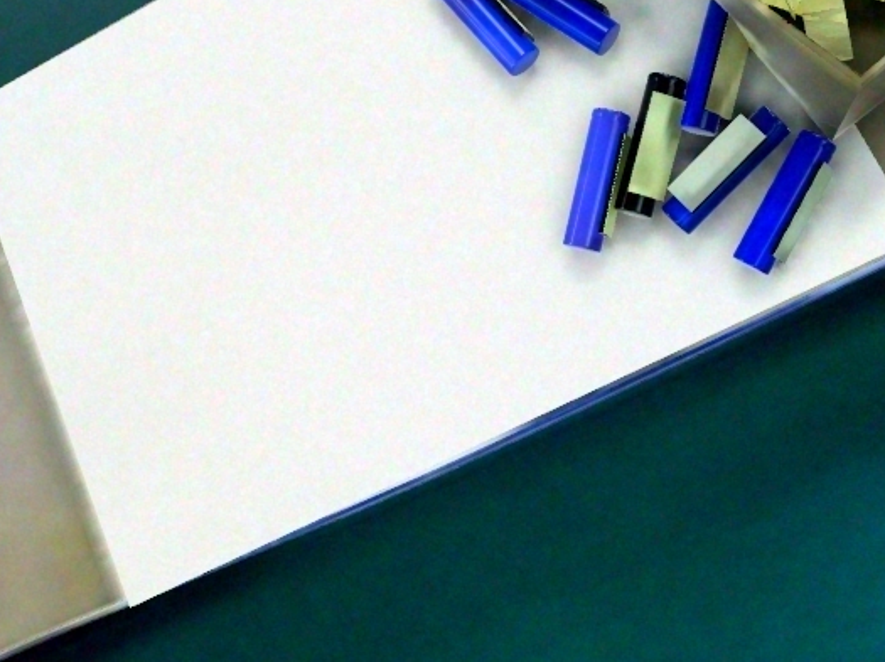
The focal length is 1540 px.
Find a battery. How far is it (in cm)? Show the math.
Location: (708, 68)
Edge pixels: (692, 62), (741, 75)
Size in pixels = sqrt((741 - 692)^2 + (75 - 62)^2) = 51 px
Actual size ≈ 2.3 cm
Depth = focal length * actual size / size in pixels = 1540 * 2.3 / 51 = 69.5 cm
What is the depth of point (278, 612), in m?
0.776
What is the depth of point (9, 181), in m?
0.838
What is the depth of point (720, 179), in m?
0.705
